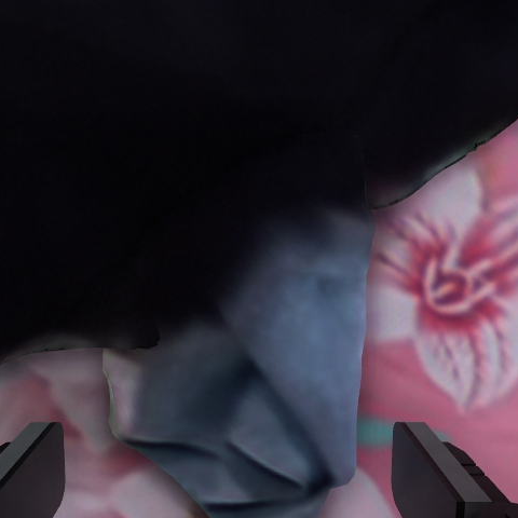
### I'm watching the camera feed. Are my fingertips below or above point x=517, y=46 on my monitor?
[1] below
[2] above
[1] below

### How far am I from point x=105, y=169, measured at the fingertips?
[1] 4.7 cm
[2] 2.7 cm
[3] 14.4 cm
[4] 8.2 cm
[4] 8.2 cm

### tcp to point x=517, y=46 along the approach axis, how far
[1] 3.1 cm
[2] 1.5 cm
[1] 3.1 cm

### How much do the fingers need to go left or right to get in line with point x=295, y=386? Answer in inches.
right: 0.7 in

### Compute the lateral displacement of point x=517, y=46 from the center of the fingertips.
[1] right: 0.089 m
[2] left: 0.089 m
[1] right: 0.089 m

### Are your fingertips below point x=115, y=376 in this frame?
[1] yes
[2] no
[1] yes

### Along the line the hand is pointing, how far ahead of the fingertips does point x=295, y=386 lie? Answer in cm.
1.0 cm

